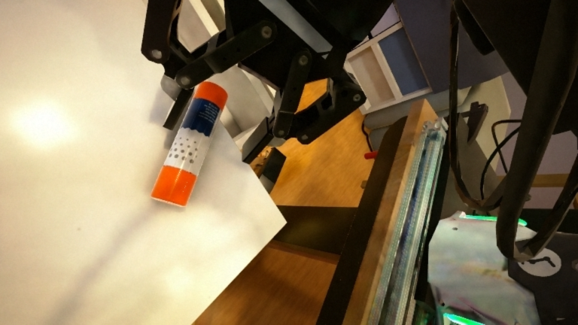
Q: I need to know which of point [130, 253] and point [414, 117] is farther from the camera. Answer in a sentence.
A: Point [414, 117] is further away.
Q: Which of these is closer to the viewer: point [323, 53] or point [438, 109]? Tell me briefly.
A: Point [323, 53].
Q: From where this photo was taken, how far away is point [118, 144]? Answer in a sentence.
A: It's about 0.189 metres away.
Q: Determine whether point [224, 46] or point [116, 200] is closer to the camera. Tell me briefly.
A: Point [224, 46].
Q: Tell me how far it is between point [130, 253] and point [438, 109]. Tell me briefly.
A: About 1.407 metres.
